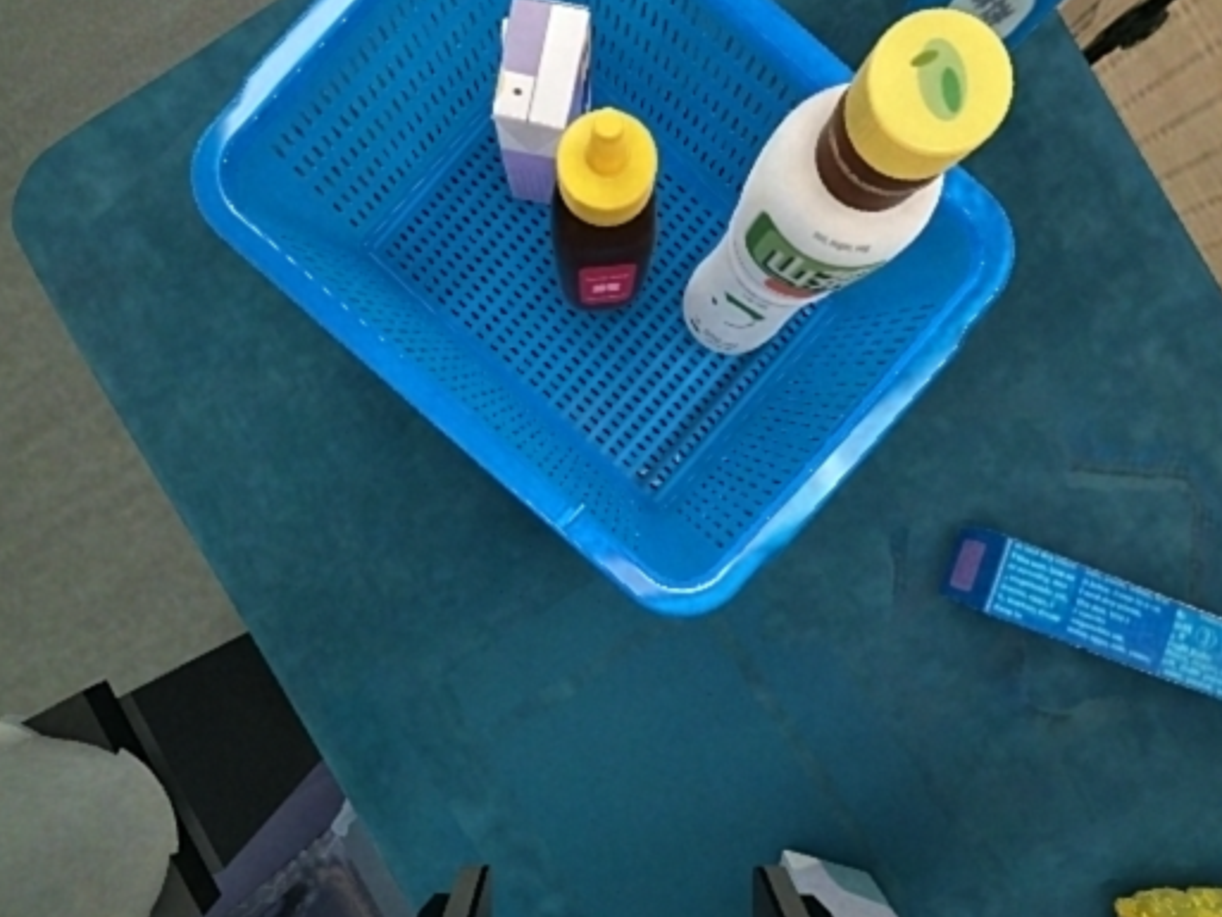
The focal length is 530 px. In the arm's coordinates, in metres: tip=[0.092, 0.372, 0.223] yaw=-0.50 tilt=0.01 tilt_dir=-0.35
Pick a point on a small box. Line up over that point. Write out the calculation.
Small box: pixel (532, 96)
Where the gripper would land: (601, 608)
Error right in the image ~ -0.039 m
Error up in the image ~ 0.292 m
Image right, in the arm's axes = (cos(yaw), sin(yaw)) = (cos(-0.50), sin(-0.50)) = (0.878, -0.479)
Image up, in the arm's axes = (-sin(yaw), cos(yaw)) = (0.479, 0.878)
Move = error right * image right + error up * image up = -0.039 * (0.878, -0.479) + 0.292 * (0.479, 0.878) = (0.106, 0.275) m
New position = tip + move = (0.092, 0.372) + (0.106, 0.275) = (0.198, 0.647) m
Length of the move = sqrt(0.106**2 + 0.275**2) = 0.295 m
Lined up to begin with (within 0.02 m)? 0.295 >= 0.02, so no
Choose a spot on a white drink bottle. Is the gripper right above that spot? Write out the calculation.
White drink bottle: pixel (827, 222)
Where the gripper would land: (601, 608)
Error right in the image ~ 0.074 m
Error up in the image ~ 0.186 m
Image right, in the arm's axes = (cos(yaw), sin(yaw)) = (cos(-0.50), sin(-0.50)) = (0.878, -0.479)
Image up, in the arm's axes = (-sin(yaw), cos(yaw)) = (0.479, 0.878)
Move = error right * image right + error up * image up = 0.074 * (0.878, -0.479) + 0.186 * (0.479, 0.878) = (0.154, 0.128) m
New position = tip + move = (0.092, 0.372) + (0.154, 0.128) = (0.246, 0.500) m
Length of the move = sqrt(0.154**2 + 0.128**2) = 0.200 m
Lined up (within 0.02 m)? 0.200 >= 0.02, so no
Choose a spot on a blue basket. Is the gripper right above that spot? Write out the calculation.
Blue basket: pixel (925, 284)
Where the gripper would land: (601, 608)
Error right in the image ~ 0.179 m
Error up in the image ~ 0.203 m
Image right, in the arm's axes = (cos(yaw), sin(yaw)) = (cos(-0.50), sin(-0.50)) = (0.878, -0.479)
Image up, in the arm's axes = (-sin(yaw), cos(yaw)) = (0.479, 0.878)
Move = error right * image right + error up * image up = 0.179 * (0.878, -0.479) + 0.203 * (0.479, 0.878) = (0.254, 0.092) m
New position = tip + move = (0.092, 0.372) + (0.254, 0.092) = (0.346, 0.464) m
Length of the move = sqrt(0.254**2 + 0.092**2) = 0.270 m
Lined up (within 0.02 m)? 0.270 >= 0.02, so no
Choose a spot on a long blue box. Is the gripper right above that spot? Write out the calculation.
Long blue box: pixel (1096, 606)
Where the gripper would land: (601, 608)
Error right in the image ~ 0.305 m
Error up in the image ~ 0.014 m
Image right, in the arm's axes = (cos(yaw), sin(yaw)) = (cos(-0.50), sin(-0.50)) = (0.878, -0.479)
Image up, in the arm's axes = (-sin(yaw), cos(yaw)) = (0.479, 0.878)
Move = error right * image right + error up * image up = 0.305 * (0.878, -0.479) + 0.014 * (0.479, 0.878) = (0.274, -0.134) m
New position = tip + move = (0.092, 0.372) + (0.274, -0.134) = (0.366, 0.238) m
Length of the move = sqrt(0.274**2 + (-0.134)**2) = 0.305 m
Lined up (within 0.02 m)? 0.305 >= 0.02, so no
